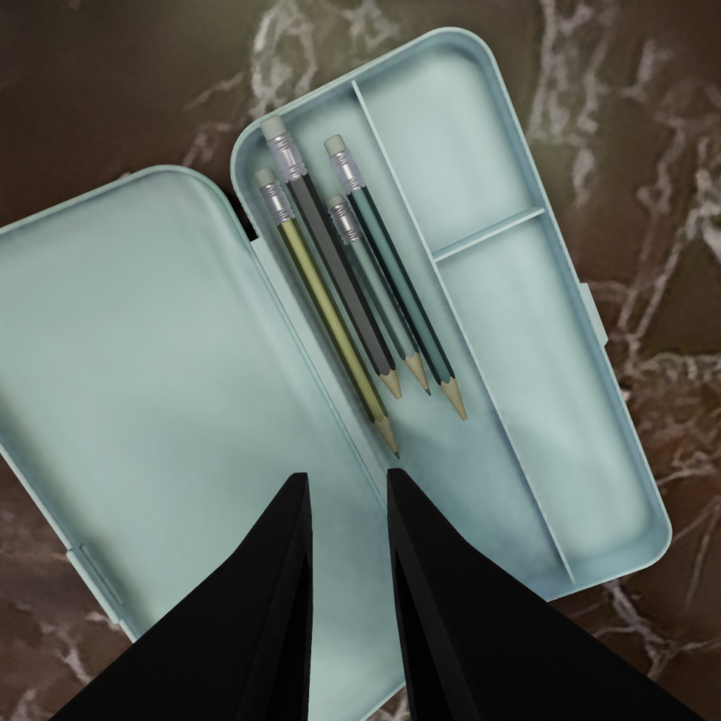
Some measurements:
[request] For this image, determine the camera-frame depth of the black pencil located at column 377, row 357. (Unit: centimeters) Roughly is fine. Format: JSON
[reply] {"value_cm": 21}
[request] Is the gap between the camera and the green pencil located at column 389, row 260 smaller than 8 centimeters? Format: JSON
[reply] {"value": false}
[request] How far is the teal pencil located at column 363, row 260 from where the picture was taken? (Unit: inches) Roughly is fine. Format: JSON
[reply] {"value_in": 8}
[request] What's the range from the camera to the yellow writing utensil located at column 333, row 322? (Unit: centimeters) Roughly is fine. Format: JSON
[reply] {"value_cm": 21}
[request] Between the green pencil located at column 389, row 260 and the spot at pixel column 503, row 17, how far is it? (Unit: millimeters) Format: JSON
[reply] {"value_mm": 83}
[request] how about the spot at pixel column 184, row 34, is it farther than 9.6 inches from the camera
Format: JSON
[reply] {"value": false}
